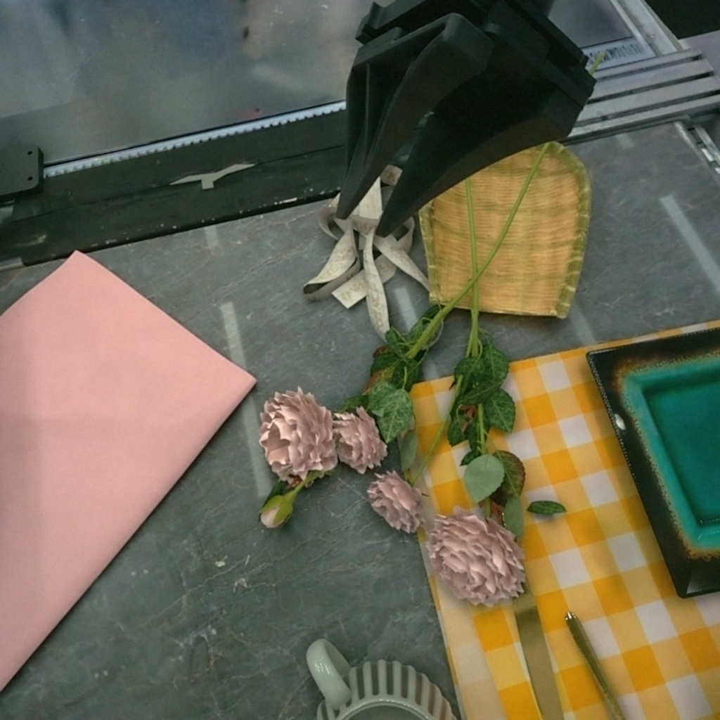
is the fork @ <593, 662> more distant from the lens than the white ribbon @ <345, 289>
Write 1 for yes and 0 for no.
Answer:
0
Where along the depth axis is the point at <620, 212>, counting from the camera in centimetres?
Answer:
roughly 50.1 centimeters
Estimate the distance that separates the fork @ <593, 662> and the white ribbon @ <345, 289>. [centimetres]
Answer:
roughly 38.4 centimeters
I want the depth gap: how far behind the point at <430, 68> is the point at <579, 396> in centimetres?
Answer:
roughly 24.2 centimeters
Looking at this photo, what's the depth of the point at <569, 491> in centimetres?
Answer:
roughly 39.8 centimeters
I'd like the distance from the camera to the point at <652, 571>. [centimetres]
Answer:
roughly 37.5 centimeters
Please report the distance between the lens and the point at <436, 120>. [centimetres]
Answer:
roughly 26.5 centimeters
